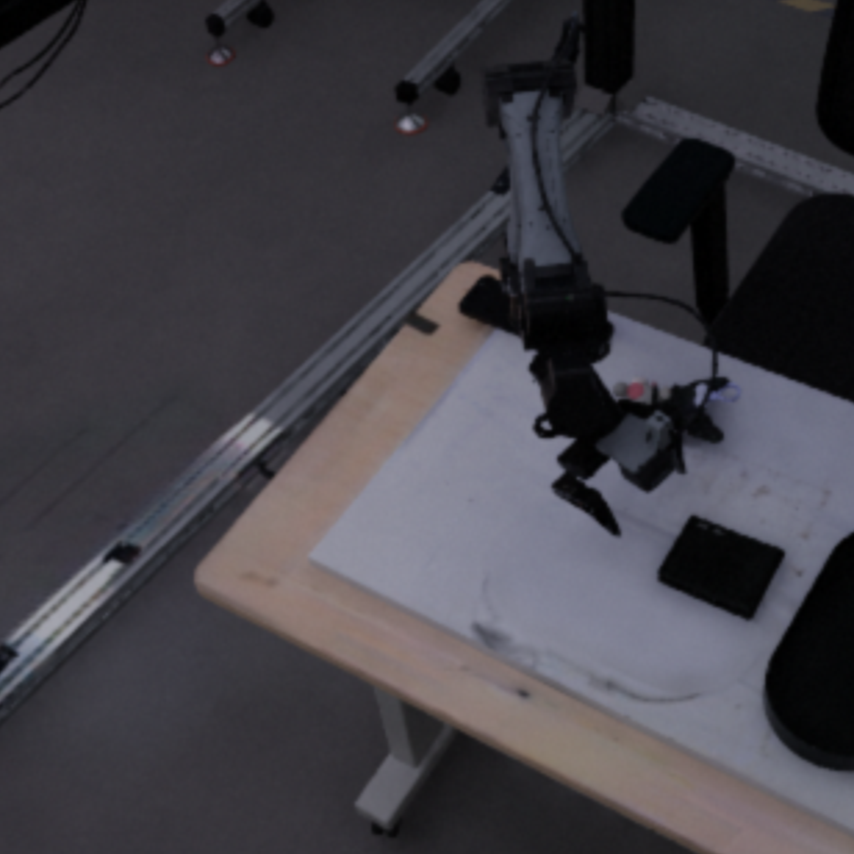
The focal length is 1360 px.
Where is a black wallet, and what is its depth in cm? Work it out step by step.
Pixel: (719, 569)
Opposite edges: (674, 545), (767, 586)
Size in pixels = √((767 - 674)² + (586 - 545)²) = 102 px
Physical size ≈ 11.1 cm
Depth = focal length × physical size / size in pixels = 1360 × 11.1 / 102 = 148.0 cm
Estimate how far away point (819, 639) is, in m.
1.430
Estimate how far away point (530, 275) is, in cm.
133.5
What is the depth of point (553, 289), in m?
1.335
